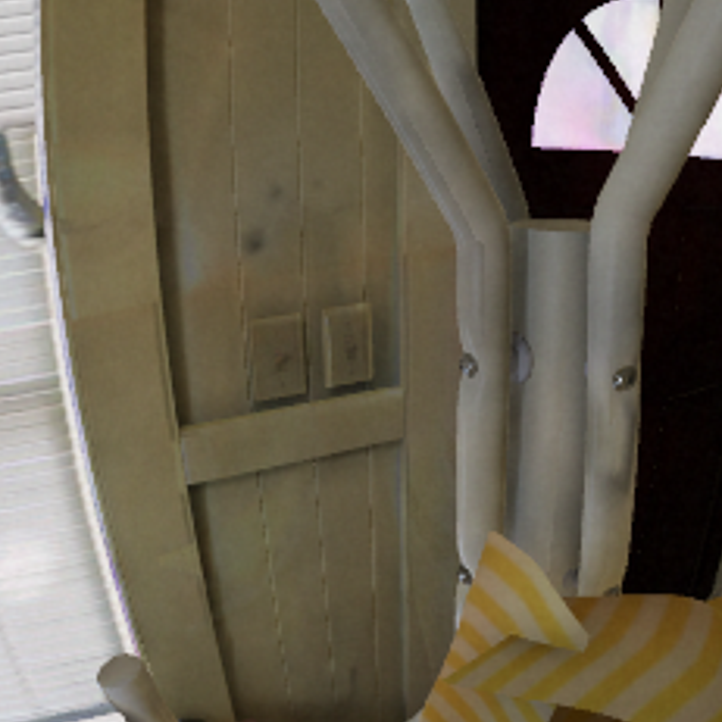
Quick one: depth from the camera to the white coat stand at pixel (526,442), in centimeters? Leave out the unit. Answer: 21.3
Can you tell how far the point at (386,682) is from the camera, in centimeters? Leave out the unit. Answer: 114.1
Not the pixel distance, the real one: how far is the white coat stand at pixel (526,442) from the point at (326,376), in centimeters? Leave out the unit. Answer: 69.9
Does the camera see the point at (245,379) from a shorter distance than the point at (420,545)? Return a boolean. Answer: true
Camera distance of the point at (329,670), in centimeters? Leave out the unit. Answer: 107.3
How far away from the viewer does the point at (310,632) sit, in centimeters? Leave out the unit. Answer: 103.1
